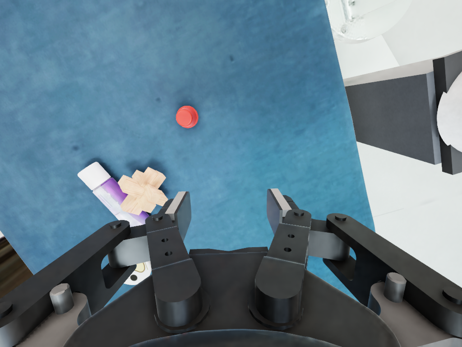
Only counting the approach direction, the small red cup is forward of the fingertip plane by 7 in.
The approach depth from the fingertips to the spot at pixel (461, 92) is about 6 in.
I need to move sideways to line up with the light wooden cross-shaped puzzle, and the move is 4 in left.
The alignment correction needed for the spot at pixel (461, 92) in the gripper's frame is 12 in right and 3 in up.
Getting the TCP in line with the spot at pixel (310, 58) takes 4 in right and 5 in up.
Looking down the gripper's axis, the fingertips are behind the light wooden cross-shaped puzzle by 6 in.
